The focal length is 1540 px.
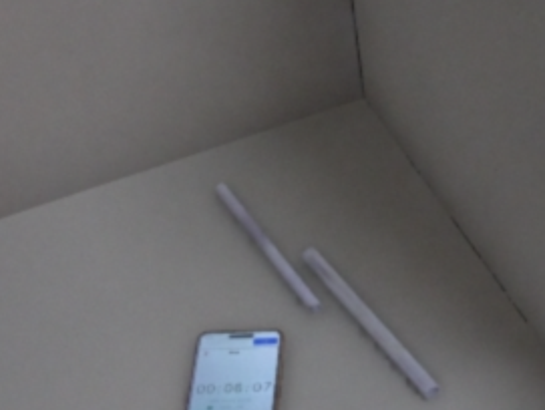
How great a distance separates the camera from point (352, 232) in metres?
1.471

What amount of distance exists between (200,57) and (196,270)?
22.0 cm

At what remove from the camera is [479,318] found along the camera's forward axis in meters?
1.362

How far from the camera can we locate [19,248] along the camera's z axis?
152.1 cm

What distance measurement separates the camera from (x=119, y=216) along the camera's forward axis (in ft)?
5.043

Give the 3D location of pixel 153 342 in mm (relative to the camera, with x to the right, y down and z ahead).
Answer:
(-108, 125, 1396)

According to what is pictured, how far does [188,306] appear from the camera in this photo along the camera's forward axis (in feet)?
4.677

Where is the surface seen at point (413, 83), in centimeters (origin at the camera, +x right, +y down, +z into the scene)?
(13.3, -11.5, 144.4)

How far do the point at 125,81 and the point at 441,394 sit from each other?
0.457 m

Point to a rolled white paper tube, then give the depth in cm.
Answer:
(391, 348), 133.3 cm

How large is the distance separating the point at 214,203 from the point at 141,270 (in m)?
0.110

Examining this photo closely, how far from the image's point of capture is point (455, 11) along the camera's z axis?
126.4 centimetres

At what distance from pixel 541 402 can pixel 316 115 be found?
46.2 centimetres

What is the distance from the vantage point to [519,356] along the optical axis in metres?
1.322

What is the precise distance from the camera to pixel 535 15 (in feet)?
3.615
